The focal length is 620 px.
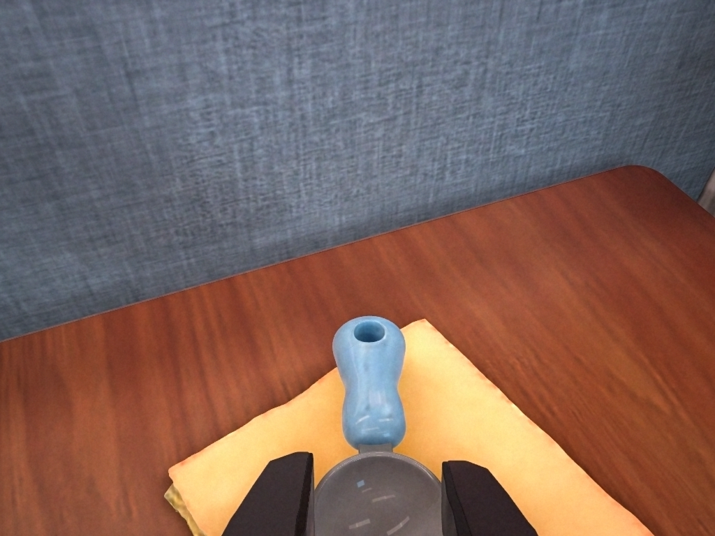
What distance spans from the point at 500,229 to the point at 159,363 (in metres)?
0.152

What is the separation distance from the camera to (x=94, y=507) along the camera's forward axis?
191 millimetres

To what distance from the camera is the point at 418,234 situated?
27.3 cm

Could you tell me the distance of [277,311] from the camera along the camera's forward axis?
244mm

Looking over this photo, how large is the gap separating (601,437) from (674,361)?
0.150 ft

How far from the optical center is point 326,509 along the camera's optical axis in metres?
0.164

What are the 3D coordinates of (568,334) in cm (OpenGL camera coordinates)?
(7.9, -2.5, -23.5)

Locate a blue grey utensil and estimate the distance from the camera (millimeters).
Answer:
(373, 492), 172 millimeters

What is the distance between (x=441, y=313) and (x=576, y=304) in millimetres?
53

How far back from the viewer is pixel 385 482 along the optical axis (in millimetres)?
171

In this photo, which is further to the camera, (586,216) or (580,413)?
(586,216)

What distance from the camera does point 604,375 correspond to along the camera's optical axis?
22.2cm

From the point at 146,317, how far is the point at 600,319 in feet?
0.574

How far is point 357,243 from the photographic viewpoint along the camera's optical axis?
269 millimetres

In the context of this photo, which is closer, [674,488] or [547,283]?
[674,488]

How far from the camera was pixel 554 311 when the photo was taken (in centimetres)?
24.2

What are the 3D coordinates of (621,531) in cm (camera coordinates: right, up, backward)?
(7.5, -7.5, -17.8)

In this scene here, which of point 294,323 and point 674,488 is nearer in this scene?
point 674,488
